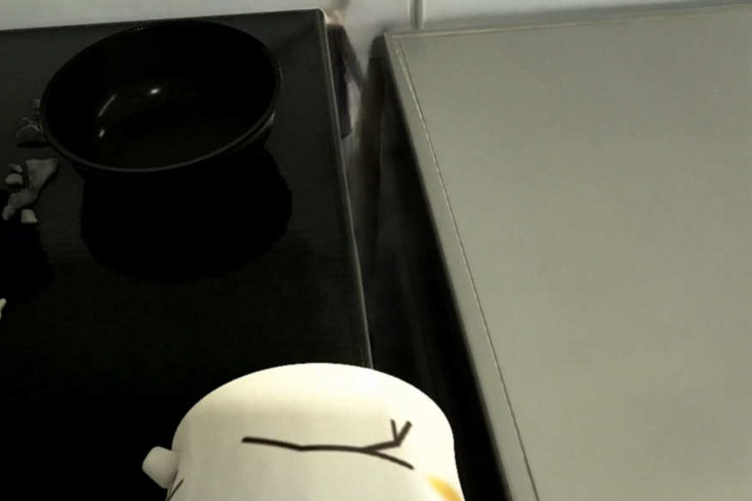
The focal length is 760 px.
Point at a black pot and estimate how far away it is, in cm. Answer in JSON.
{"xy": [149, 128], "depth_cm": 57.4}
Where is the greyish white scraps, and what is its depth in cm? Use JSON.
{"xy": [40, 175], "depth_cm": 53.9}
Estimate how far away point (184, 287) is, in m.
0.47
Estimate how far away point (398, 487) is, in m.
0.14
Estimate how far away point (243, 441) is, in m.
0.14
